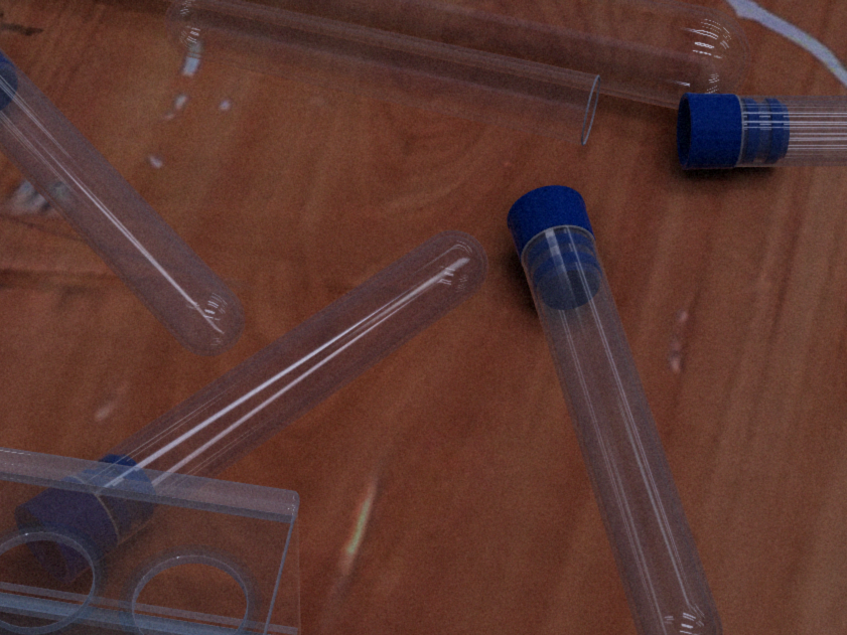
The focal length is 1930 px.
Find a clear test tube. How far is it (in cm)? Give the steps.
Position in the image: (836, 120)
Edge pixels: (823, 95), (823, 166)
Apparent size = 166 - 95 = 71 px
Real size ≈ 1.2 cm
Distance from the camera = focal length · real size / apparent size = 1930 · 1.2 / 71 = 32.6 cm
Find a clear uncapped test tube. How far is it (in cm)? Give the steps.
Position in the image: (188, 21)
Edge pixels: (164, 21), (595, 111)
Apparent size = √((595 - 164)² + (111 - 21)²) = 440 px
Real size ≈ 7.6 cm
Distance from the camera = focal length · real size / apparent size = 1930 · 7.6 / 440 = 33.3 cm
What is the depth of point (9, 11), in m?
0.35
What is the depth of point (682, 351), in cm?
30.2
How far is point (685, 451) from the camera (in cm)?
28.9
